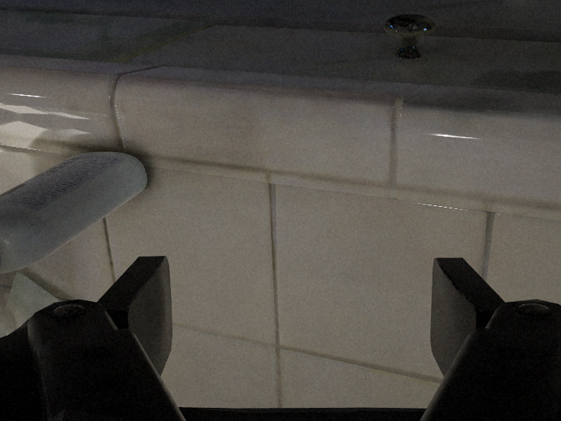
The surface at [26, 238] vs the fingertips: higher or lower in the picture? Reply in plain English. The surface at [26, 238] is higher in the picture.
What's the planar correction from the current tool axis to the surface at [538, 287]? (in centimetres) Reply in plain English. To line the gripper up with the surface at [538, 287] in its own frame, it should move 11.4 centimetres to the right and 5.1 centimetres down.
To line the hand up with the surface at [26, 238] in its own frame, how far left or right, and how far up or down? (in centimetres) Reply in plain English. The sideways and vertical offset from the gripper's axis to the surface at [26, 238] is 12.1 centimetres to the left and 2.3 centimetres down.
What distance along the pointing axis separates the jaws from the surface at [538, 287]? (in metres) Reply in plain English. Projected onto the approach axis, the distance from the fingertips to the surface at [538, 287] comes to 0.163 metres.
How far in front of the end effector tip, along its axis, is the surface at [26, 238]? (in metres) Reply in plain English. The gripper's remaining advance to be level with the surface at [26, 238] is 0.147 metres.
